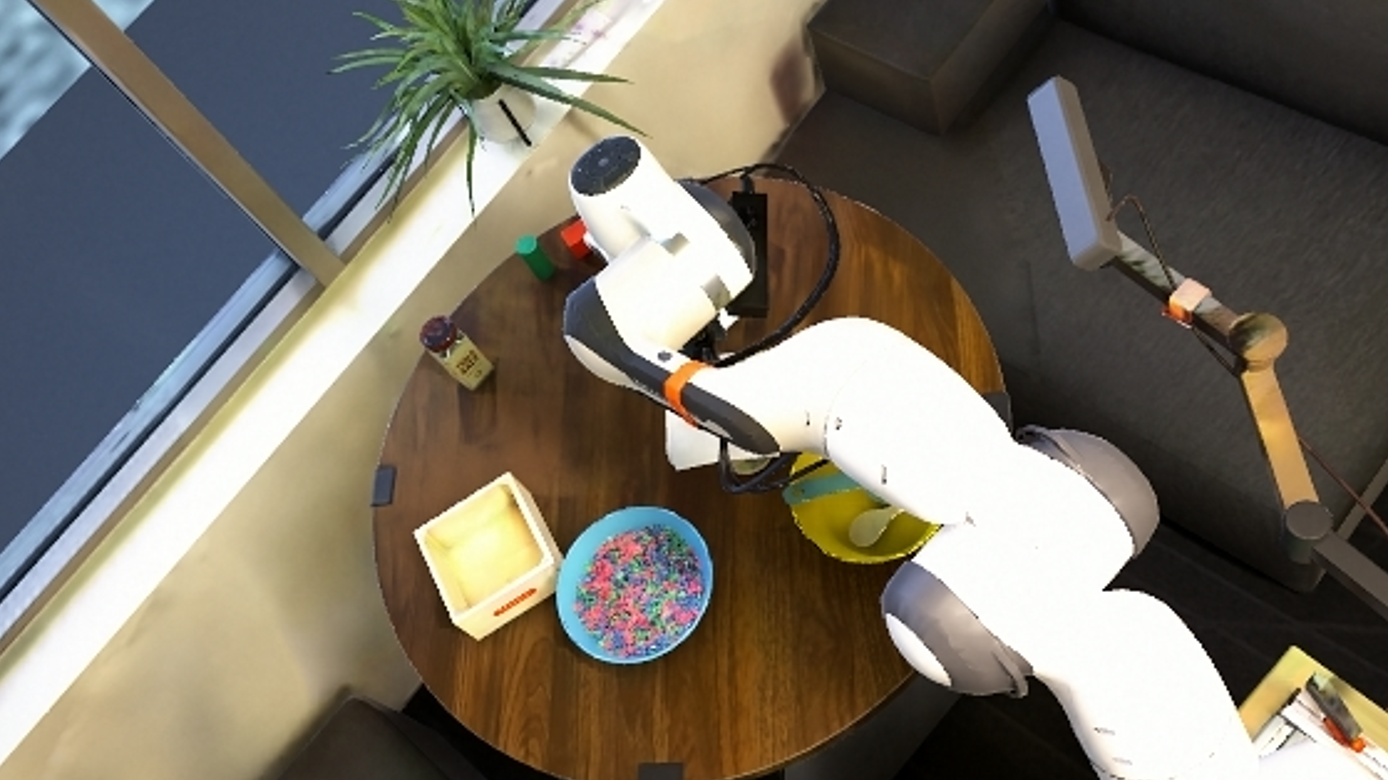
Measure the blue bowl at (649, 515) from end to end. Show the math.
Real span ≈ 17.1 cm
Edges: (556, 585), (712, 585)
Span in the image = 712 − 556 = 156 px
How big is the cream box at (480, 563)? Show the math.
Real span ≈ 14.1 cm
Edges: (439, 590), (545, 523)
Span in the image = √((545 − 439)² + (590 − 523)²) = 125 px
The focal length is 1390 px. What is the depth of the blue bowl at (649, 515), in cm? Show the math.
Distance = focal length × real span ÷ span in the image = 1390 × 17.1 ÷ 156 = 152.4 cm
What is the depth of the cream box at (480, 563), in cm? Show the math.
Distance = focal length × real span ÷ span in the image = 1390 × 14.1 ÷ 125 = 156.8 cm
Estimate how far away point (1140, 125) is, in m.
2.378
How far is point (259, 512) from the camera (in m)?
2.098
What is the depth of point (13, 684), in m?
2.003
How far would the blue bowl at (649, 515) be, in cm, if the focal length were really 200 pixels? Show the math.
Distance = focal length × real span ÷ span in the image = 200 × 17.1 ÷ 156 = 21.9 cm
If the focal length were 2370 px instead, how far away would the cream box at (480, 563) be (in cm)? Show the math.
Distance = focal length × real span ÷ span in the image = 2370 × 14.1 ÷ 125 = 267.3 cm
